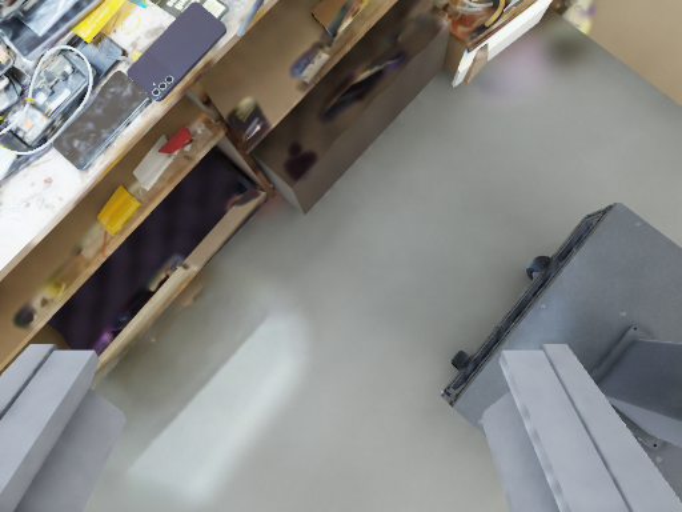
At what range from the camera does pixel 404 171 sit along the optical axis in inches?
53.50

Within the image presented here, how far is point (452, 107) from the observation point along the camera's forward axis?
1.381 metres

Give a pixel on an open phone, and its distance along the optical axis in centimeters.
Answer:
(48, 108), 63.4 centimeters

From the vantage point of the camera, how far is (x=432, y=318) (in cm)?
129.3

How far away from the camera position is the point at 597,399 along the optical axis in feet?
0.223

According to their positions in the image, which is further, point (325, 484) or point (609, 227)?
point (325, 484)

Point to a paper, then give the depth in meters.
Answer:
[148,178], 0.811 meters

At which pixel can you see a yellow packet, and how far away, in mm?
(127, 204), 801 mm

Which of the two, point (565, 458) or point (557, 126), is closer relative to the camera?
point (565, 458)

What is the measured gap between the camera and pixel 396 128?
4.525 ft

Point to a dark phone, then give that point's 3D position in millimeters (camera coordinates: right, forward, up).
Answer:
[165,56], at (-268, 645, 304)

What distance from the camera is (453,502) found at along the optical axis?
1.221 metres

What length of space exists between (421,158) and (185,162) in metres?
0.795

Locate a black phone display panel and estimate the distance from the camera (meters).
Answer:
(123, 103), 0.640 meters

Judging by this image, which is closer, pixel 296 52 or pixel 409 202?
pixel 296 52

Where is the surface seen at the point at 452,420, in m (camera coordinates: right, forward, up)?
(0.330, 1.251, -0.488)

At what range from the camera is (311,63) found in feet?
3.145

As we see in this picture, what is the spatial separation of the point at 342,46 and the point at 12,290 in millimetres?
842

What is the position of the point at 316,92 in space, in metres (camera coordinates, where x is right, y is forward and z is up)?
(-0.068, 1.155, 0.447)

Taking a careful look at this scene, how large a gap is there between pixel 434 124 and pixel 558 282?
70.3 cm

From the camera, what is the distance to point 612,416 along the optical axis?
0.065m

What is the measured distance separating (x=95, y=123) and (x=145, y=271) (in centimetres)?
66.3
